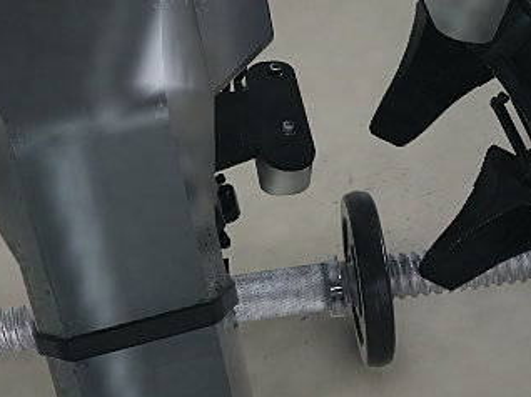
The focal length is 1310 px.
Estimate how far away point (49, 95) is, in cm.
24.4
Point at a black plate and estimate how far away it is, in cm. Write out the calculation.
Location: (363, 246)
Endpoints: (356, 190), (381, 368)
Size in the image = sqrt((381 - 356)**2 + (368 - 190)**2) = 180 px
True size ~ 9.2 cm
Distance = focal length * true size / size in the image = 1310 * 9.2 / 180 = 67.0 cm
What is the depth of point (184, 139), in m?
0.255
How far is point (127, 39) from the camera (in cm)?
24.7
